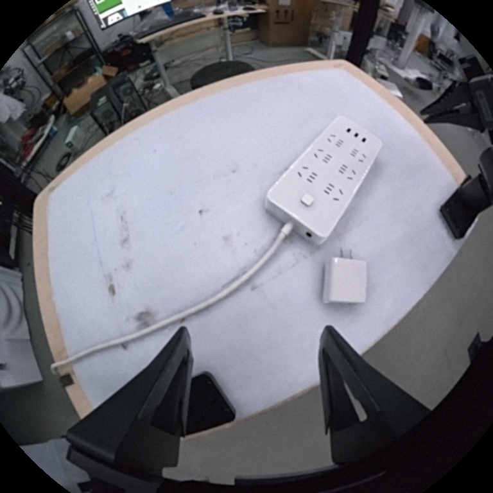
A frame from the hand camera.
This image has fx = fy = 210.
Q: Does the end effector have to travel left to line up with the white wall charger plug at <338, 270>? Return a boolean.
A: False
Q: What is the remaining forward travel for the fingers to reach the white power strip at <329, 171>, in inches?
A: 7.6 inches
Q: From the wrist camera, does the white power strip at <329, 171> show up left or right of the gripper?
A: Right
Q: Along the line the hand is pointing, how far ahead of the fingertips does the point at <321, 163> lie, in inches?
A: 7.9 inches
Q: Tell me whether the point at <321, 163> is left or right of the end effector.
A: Right
